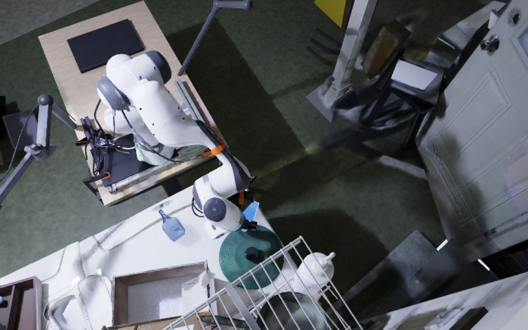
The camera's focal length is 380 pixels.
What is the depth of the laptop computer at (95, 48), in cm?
192.8
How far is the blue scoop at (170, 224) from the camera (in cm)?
147.5
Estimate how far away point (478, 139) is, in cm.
205.3
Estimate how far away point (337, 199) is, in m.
2.560
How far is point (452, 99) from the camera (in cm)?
227.1
